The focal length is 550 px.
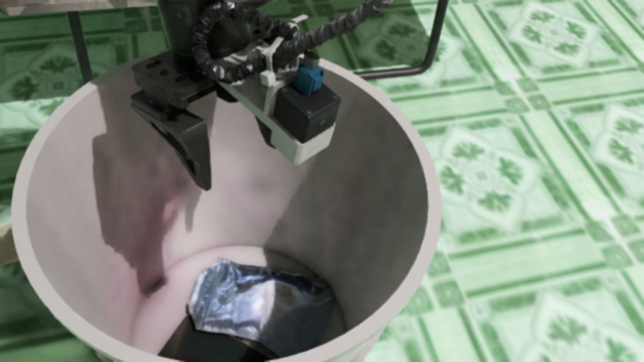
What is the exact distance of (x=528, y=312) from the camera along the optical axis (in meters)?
0.71

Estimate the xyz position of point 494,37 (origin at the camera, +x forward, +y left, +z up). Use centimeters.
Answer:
(106.2, -33.2, 27.6)

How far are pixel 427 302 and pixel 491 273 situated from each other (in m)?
0.10

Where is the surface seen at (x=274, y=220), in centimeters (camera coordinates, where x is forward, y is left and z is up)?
(67.3, 5.8, -4.8)

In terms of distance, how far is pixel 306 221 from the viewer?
65.0 cm

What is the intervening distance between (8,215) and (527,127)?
0.80 meters

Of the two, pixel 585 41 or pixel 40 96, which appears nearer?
pixel 40 96

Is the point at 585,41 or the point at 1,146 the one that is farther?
the point at 585,41

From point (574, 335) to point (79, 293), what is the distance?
0.58 metres

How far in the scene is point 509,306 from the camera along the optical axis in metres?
0.71

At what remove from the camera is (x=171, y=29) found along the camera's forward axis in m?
0.36

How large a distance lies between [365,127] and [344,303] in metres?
0.26

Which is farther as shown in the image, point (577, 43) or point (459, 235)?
point (577, 43)

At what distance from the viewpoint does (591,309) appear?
2.372 ft

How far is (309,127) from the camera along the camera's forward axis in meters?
0.33

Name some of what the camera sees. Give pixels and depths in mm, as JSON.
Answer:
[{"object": "silver foil bag", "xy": [221, 304], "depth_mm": 660}]

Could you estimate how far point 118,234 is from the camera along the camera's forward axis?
0.57 m

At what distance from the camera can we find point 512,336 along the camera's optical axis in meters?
0.69
